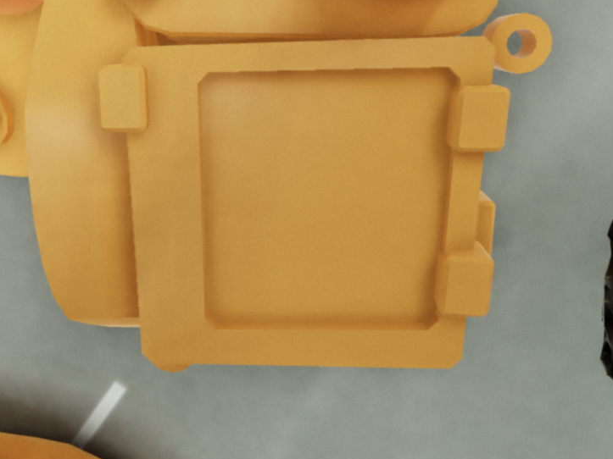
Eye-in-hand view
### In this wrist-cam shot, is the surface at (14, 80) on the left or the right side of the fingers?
left

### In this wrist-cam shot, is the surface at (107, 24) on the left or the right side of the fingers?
left

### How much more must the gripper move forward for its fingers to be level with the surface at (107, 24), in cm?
2.0

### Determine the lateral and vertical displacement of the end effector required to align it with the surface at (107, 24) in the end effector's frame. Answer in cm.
2.1 to the left, 2.9 up

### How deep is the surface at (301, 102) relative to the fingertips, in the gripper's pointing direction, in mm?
9

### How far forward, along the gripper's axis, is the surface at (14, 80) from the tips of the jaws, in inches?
2.0

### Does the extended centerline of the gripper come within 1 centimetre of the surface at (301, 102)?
no

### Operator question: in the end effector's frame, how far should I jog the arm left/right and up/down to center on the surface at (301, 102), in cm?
0.7 to the right, 2.0 up

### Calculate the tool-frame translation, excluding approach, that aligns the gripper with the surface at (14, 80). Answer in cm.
5.1 to the left, 1.2 up

